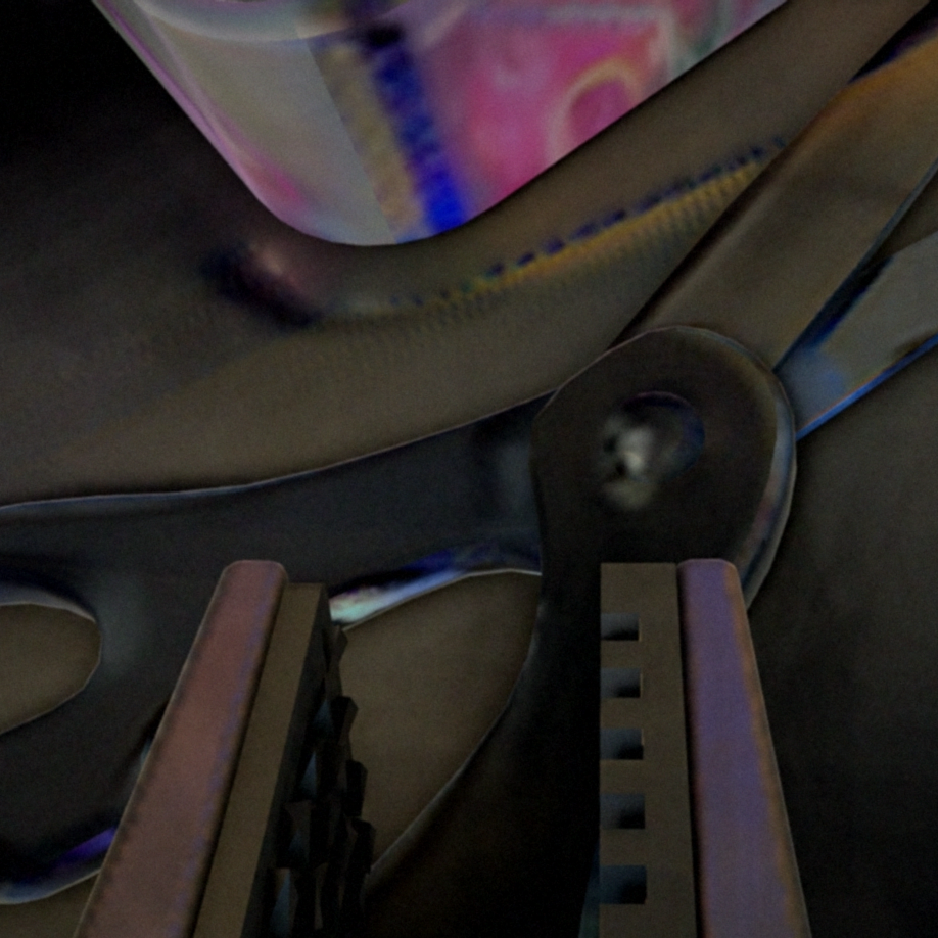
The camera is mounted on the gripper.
[INFO] the point at <224, 562> left/right of gripper: left
[INFO] the point at <224, 562> z-depth (inches): 5.7
[INFO] the point at <316, 21> side relative to gripper (left/right): left
[INFO] the point at <874, 293> L/R of the jaws: right
[INFO] the point at <874, 293> depth from viewpoint (inches): 6.0
